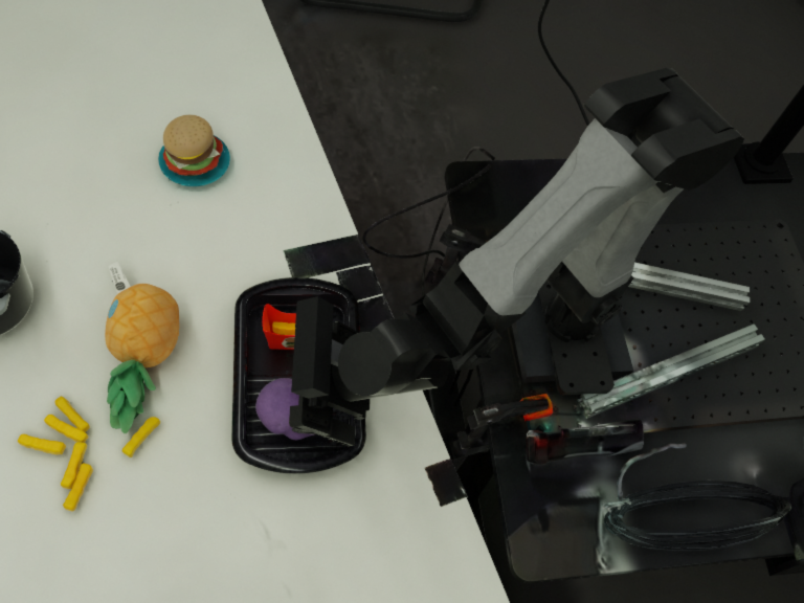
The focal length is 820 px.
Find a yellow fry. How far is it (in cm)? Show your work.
Location: (140, 432)
Edge pixels: (125, 454), (156, 417)
Size in the image = √((156 − 125)² + (454 − 417)²) = 48 px
True size ≈ 5.3 cm
Distance = focal length × true size / size in the image = 820 × 5.3 / 48 = 90.5 cm
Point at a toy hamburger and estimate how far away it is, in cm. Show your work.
Location: (197, 141)
Edge pixels: (163, 136), (213, 136)
Size in the image = 213 − 163 = 50 px
True size ≈ 6.5 cm
Distance = focal length × true size / size in the image = 820 × 6.5 / 50 = 106.6 cm
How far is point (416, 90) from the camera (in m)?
2.351
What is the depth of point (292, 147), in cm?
119.5
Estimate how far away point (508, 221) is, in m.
1.166
